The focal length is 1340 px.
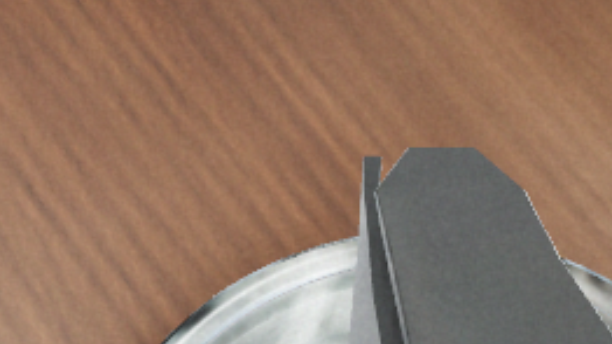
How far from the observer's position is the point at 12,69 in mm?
234

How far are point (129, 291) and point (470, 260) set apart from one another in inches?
4.85

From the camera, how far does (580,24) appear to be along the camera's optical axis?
0.814ft

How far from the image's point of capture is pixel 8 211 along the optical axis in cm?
22.2

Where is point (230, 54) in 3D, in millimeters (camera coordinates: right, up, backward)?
(-14, 21, -239)

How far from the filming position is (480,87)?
0.789 feet

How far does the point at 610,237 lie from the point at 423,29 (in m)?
0.050

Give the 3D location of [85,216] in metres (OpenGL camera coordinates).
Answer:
(-0.037, -0.007, -0.223)

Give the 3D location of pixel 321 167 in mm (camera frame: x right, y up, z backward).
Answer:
(3, 1, -231)

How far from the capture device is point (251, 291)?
0.615 ft

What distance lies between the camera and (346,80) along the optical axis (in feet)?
0.783

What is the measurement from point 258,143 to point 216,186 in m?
0.011

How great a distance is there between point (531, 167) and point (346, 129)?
0.032 meters

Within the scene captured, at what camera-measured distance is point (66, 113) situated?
9.10 inches

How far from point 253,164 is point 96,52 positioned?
0.035 m

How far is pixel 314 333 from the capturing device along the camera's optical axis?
20.7 cm

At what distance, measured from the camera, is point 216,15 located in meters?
0.243
